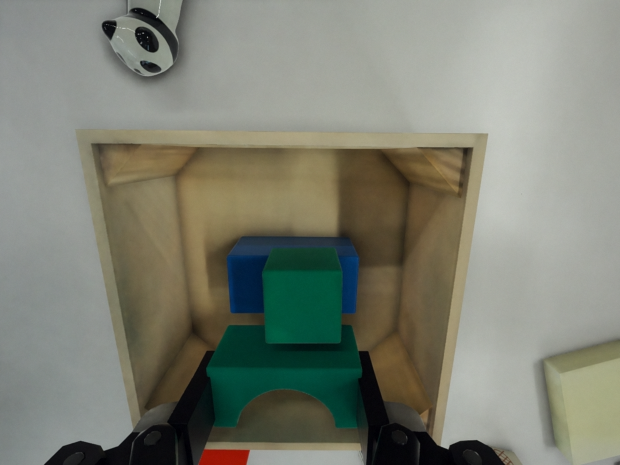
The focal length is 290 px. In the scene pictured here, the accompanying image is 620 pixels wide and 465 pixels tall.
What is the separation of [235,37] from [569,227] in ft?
0.676

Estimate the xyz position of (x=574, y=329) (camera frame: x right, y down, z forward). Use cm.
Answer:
(16.5, 6.0, 18.1)

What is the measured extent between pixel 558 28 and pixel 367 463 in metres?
0.205

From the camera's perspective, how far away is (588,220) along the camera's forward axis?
163 millimetres

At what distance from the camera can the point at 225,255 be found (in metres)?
0.163

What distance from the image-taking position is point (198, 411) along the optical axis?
0.330ft

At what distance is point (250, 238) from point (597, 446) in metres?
0.260

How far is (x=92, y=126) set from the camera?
150 millimetres

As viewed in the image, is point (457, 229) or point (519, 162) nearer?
point (457, 229)

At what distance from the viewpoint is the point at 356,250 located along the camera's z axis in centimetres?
16.2

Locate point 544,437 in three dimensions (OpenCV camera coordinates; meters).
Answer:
(0.165, 0.144, 0.204)

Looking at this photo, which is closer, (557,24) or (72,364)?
(557,24)

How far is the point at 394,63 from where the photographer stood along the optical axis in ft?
0.467

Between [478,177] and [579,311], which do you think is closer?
[478,177]

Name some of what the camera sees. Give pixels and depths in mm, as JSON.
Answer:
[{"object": "panda figurine", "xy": [144, 21], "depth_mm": 123}, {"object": "green arch block", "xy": [335, 368], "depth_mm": 111}]

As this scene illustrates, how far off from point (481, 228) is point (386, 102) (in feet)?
0.289

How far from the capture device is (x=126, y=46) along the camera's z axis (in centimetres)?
12.2

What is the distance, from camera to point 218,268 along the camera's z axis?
16.5 centimetres
